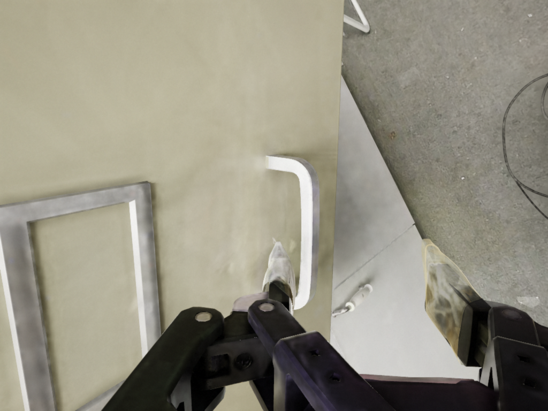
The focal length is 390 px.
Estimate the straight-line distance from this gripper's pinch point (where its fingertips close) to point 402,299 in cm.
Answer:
82.7

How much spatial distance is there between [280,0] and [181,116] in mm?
100

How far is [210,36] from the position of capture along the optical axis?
0.176 meters

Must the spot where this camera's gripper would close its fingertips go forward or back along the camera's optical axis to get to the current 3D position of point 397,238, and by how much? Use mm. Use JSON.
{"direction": "forward", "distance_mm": 874}

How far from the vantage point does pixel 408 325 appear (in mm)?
904

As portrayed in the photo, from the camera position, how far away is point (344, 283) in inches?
30.62

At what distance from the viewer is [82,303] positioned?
0.142 meters

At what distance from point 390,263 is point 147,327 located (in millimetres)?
879

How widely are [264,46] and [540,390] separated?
19.0cm

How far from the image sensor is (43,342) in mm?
130

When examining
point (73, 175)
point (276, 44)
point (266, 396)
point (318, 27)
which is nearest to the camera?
point (266, 396)

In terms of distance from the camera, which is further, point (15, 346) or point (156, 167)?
point (156, 167)

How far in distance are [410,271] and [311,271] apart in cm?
89.0

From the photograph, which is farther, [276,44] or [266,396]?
[276,44]

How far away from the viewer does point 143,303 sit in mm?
162

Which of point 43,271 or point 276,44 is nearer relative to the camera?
point 43,271

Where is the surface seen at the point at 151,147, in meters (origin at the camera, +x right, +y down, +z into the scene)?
(-0.050, -0.024, 0.158)

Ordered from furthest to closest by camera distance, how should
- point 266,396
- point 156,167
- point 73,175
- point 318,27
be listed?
point 318,27
point 156,167
point 73,175
point 266,396

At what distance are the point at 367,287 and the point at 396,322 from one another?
166 millimetres

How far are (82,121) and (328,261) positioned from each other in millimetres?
228

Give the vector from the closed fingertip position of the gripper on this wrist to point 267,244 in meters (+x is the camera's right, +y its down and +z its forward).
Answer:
(-0.037, 0.004, 0.052)

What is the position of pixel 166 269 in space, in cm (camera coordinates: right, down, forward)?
(-4.8, 2.9, 17.3)

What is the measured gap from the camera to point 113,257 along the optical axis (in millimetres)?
150

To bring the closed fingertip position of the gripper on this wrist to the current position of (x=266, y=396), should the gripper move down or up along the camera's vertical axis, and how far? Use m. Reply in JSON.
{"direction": "down", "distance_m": 0.035}

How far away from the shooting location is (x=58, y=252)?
13.2 centimetres

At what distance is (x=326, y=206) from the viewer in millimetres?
299

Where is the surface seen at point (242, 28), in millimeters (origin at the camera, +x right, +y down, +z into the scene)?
(-16, -89, 193)
